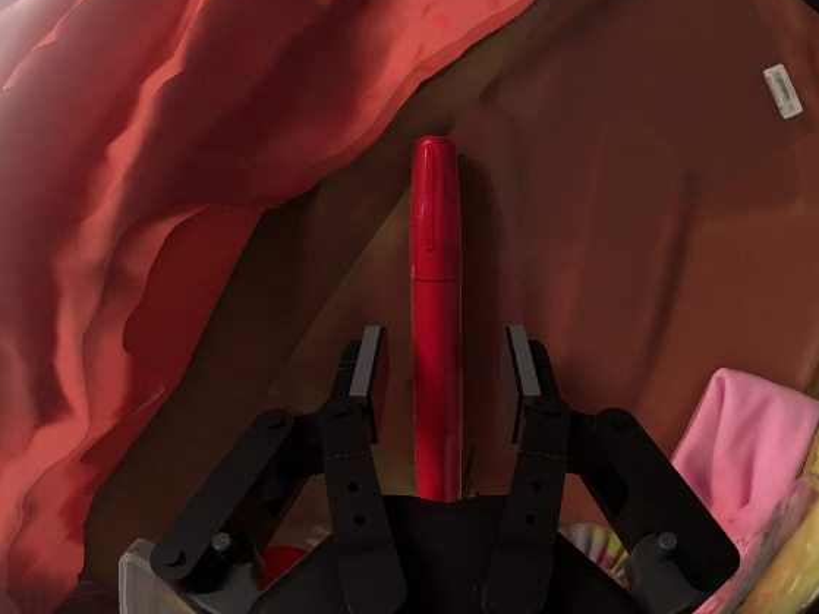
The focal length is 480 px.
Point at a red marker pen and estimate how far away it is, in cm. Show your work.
Location: (431, 383)
Endpoints: (413, 390), (461, 390)
Apparent size = 461 - 413 = 48 px
Real size ≈ 1.8 cm
Depth = focal length * real size / apparent size = 480 * 1.8 / 48 = 18.0 cm
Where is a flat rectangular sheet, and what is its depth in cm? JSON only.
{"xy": [645, 110], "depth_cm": 18.0}
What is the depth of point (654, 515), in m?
0.10
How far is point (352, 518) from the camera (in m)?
0.09
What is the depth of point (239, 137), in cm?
14.4
